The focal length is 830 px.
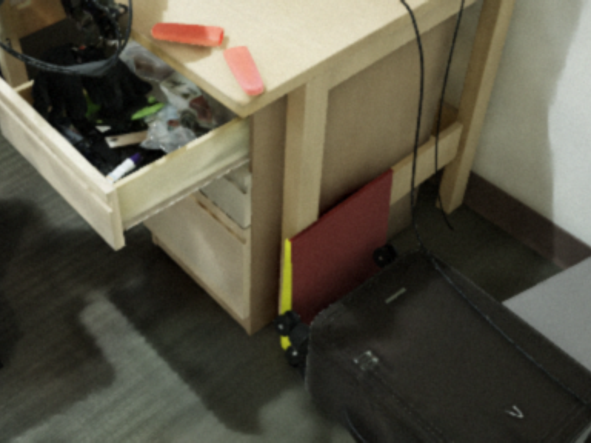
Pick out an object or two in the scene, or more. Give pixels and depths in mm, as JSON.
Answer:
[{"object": "open wooden drawer", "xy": [88, 186], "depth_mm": 1344}]

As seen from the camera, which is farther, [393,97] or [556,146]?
[556,146]

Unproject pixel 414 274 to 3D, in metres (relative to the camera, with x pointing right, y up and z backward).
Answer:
(0.254, -0.113, -1.772)

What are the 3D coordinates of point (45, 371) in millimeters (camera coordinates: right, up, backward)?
(-551, -331, -1819)

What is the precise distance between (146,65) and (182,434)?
76.0cm

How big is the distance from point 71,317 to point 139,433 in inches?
13.82

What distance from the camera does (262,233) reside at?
167.8 centimetres

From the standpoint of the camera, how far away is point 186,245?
1.879 metres

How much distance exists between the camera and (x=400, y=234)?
214.5 centimetres

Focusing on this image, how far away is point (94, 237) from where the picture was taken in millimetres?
2094

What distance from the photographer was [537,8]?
5.812ft

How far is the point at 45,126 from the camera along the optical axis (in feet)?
4.516

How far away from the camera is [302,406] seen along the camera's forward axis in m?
1.787

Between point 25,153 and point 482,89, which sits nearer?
point 25,153

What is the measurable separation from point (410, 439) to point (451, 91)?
3.018 ft

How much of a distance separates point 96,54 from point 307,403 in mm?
848

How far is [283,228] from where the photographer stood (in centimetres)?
167.3

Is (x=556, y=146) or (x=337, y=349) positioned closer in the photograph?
(x=337, y=349)
